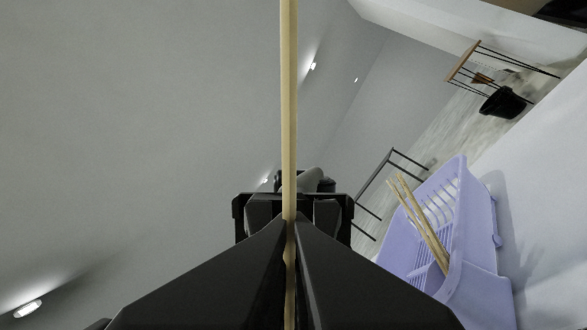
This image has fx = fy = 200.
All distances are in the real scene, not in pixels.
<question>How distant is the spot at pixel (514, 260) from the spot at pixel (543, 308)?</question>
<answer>7.9 centimeters.</answer>
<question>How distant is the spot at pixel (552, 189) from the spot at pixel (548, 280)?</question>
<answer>15.4 centimeters.</answer>
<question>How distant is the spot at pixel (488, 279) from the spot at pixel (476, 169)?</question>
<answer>40.0 centimeters.</answer>
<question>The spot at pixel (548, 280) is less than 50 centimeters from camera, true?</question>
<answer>Yep.</answer>
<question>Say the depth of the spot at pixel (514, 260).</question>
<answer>29.4 centimeters.</answer>
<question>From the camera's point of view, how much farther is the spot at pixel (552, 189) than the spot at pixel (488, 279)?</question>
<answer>4.3 centimeters.</answer>
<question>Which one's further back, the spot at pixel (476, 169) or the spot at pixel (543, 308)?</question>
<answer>The spot at pixel (476, 169).</answer>
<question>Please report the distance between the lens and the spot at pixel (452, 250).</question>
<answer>28.1 centimeters.</answer>
